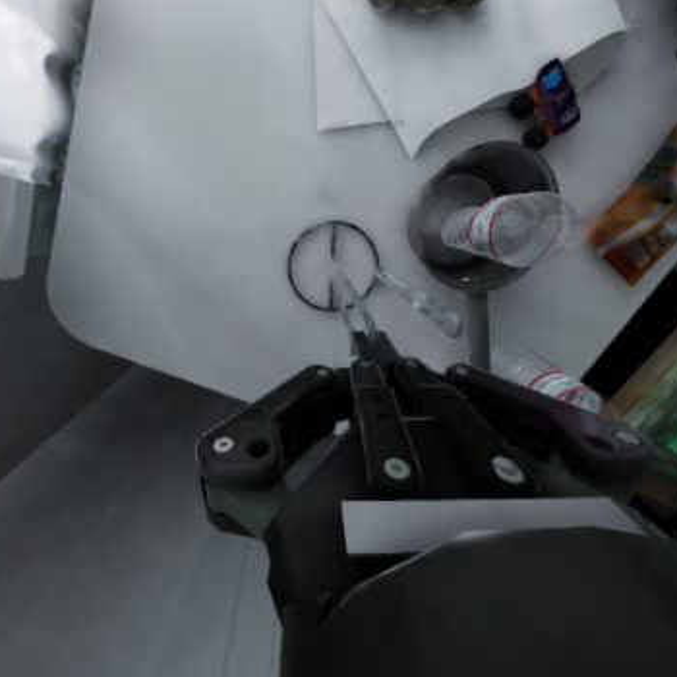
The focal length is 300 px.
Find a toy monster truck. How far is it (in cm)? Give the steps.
Position in the image: (552, 74)
Edge pixels: (532, 89), (562, 133)
Size in the image = sqrt((562 - 532)^2 + (133 - 89)^2) = 53 px
Real size ≈ 6.0 cm
Depth = focal length * real size / size in the image = 300 * 6.0 / 53 = 34.0 cm
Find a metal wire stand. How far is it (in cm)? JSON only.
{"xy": [457, 331], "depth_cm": 19.5}
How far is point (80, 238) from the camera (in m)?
0.395
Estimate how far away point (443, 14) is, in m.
0.319
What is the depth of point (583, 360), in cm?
47.6
